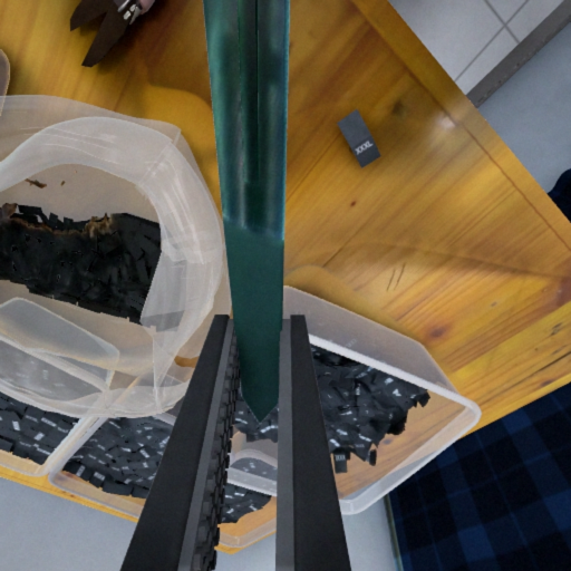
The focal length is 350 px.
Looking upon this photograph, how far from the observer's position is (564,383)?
0.33 metres

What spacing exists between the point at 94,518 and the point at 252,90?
625 mm

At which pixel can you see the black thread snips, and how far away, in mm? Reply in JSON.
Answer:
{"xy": [115, 20], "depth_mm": 178}

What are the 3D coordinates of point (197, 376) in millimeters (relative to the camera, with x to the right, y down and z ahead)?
(-22, 23, 87)

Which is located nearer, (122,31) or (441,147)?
(122,31)

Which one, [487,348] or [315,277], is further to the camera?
[487,348]

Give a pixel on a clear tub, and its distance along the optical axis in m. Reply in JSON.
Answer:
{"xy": [389, 357], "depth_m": 0.241}

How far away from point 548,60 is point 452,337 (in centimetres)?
71.5

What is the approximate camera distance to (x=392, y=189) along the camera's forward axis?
23.3 centimetres

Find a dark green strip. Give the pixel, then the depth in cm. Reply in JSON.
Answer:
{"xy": [243, 136], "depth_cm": 7.2}

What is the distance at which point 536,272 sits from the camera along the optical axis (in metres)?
0.27

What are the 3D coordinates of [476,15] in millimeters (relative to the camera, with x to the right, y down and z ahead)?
(420, -594, 767)

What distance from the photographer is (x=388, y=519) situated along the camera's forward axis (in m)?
0.38

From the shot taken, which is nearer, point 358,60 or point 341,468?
point 358,60

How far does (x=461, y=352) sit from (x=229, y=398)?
0.28 m

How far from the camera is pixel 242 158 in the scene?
7.5 cm

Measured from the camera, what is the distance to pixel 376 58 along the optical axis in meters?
0.20

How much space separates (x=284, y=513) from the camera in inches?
2.46

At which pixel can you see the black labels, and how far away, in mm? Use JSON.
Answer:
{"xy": [344, 451], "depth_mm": 340}

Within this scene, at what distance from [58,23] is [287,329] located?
21.6cm

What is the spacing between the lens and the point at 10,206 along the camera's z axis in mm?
235
